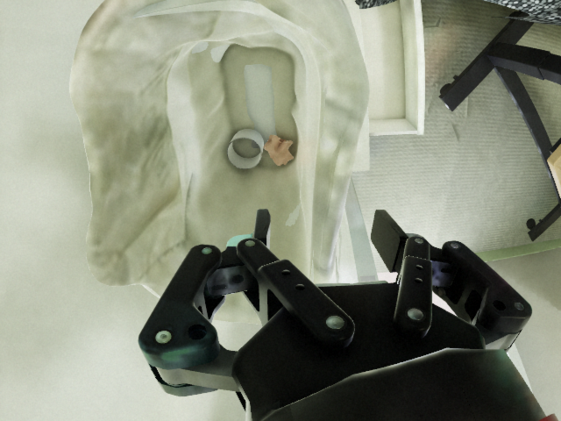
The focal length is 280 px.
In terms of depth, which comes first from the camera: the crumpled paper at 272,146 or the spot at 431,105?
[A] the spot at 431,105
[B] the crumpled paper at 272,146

B

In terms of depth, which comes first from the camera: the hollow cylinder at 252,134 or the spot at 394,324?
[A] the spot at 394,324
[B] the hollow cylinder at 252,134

A

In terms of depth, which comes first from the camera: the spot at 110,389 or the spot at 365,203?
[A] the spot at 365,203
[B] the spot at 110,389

B

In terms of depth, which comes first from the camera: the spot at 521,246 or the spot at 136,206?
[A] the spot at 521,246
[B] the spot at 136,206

B

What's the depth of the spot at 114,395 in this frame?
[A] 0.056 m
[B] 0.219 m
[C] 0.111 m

B

